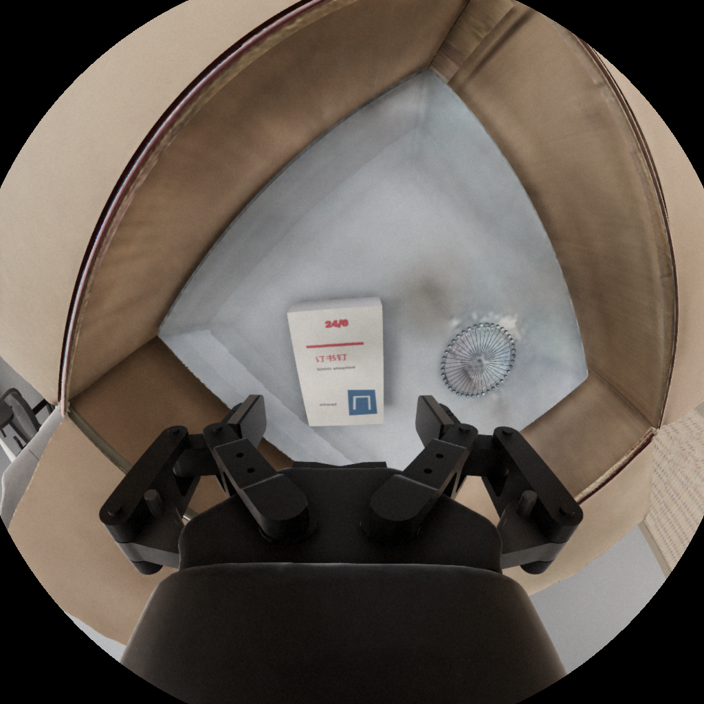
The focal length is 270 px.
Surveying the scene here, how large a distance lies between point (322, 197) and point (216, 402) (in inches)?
7.97

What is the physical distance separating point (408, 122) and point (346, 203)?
0.077m

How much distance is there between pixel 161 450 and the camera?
0.076 meters

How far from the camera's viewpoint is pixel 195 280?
0.167 m

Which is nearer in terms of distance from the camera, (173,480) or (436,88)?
(173,480)

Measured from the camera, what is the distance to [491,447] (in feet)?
0.305

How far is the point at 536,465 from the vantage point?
0.070m

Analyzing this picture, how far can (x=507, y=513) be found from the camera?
0.061 metres

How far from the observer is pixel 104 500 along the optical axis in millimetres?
100

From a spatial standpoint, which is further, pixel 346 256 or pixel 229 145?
pixel 346 256

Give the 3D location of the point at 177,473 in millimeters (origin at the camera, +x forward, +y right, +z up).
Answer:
(88, -73, -51)

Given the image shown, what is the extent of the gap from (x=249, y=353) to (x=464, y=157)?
0.234m

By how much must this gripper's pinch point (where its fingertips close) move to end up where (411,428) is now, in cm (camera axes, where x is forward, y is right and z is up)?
(12.0, 6.9, -4.9)

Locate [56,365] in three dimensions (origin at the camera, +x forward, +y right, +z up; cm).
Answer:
(7.8, -15.5, -0.7)

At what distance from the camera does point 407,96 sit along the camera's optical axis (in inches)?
4.55

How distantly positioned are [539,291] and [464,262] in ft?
0.233

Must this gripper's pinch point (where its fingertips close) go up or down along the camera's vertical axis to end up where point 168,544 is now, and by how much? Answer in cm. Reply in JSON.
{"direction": "down", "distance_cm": 1.9}

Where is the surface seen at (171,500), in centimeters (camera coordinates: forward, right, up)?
(6.8, -6.2, -5.1)

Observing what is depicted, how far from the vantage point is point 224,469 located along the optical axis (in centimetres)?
7.0

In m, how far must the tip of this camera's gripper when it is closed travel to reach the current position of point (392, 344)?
0.096

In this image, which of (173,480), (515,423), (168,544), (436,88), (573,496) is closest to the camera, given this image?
(168,544)

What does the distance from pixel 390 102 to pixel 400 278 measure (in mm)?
134

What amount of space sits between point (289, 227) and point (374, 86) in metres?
0.113

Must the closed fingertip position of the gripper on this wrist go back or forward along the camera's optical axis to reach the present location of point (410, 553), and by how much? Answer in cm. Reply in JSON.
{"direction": "back", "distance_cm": 10.3}

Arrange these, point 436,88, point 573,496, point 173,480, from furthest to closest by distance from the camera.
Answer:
point 573,496 → point 436,88 → point 173,480

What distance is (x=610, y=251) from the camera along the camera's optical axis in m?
0.102

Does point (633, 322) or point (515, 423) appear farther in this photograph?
point (515, 423)
